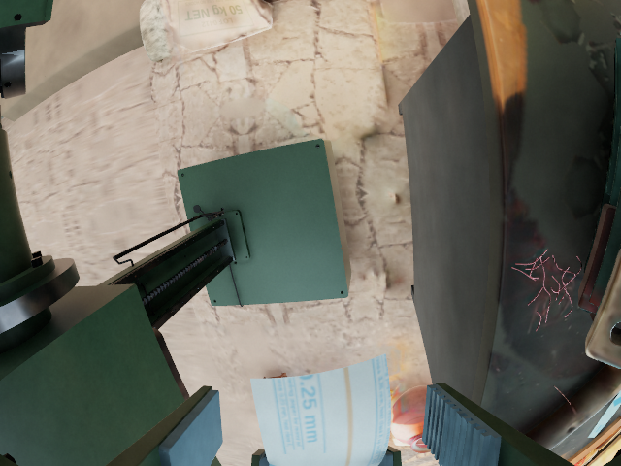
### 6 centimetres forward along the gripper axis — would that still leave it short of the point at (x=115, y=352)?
yep

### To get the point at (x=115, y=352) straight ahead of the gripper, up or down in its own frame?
Move the gripper down.

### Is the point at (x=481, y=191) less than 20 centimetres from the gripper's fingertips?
nope

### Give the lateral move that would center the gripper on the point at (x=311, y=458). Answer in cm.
0.5 centimetres left, roughly.

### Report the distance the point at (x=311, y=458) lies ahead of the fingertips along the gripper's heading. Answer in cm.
About 1.1 centimetres.

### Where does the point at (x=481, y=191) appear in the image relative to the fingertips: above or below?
The point at (x=481, y=191) appears above the fingertips in the image.

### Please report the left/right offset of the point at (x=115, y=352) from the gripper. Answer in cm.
I'd say 16.7 centimetres left.

